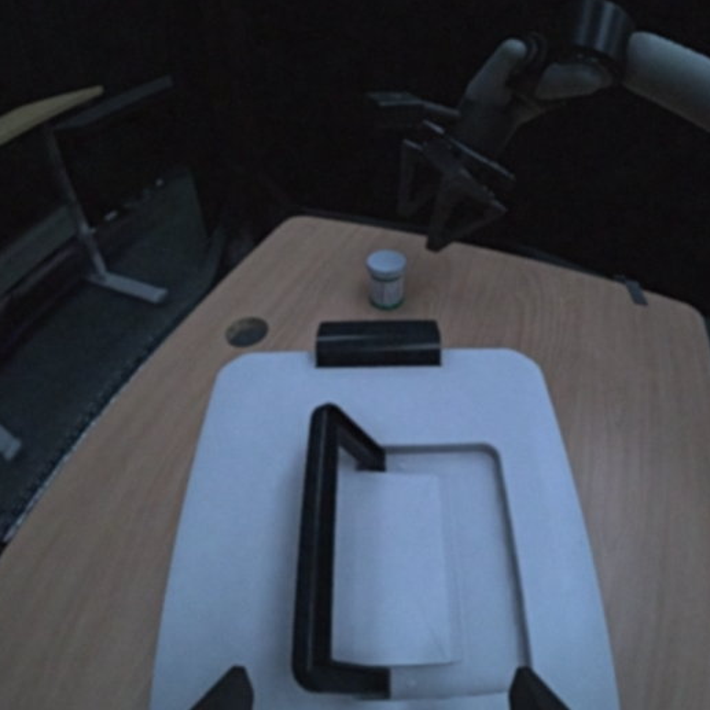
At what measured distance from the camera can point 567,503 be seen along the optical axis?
0.563ft

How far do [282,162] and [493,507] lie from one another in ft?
5.459

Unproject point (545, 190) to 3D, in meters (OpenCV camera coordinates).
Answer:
(0.586, -0.519, 1.261)

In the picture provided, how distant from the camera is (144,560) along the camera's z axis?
301 millimetres

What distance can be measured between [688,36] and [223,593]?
4.358 feet

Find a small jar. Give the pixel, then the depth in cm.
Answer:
[383,293], 47.4 cm

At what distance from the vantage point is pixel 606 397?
388mm

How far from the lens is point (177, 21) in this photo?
1065 mm

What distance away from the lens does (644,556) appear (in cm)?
27.5

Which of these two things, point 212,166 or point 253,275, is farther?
point 212,166

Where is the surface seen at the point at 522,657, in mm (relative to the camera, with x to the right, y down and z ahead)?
(61, 113, 134)

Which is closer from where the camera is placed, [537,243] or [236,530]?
[236,530]

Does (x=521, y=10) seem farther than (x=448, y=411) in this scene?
Yes

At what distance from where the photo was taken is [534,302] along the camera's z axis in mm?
490

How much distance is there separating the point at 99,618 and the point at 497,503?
302 millimetres

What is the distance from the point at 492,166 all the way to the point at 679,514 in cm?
34.0

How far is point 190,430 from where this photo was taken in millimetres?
389

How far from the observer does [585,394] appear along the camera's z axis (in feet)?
1.286
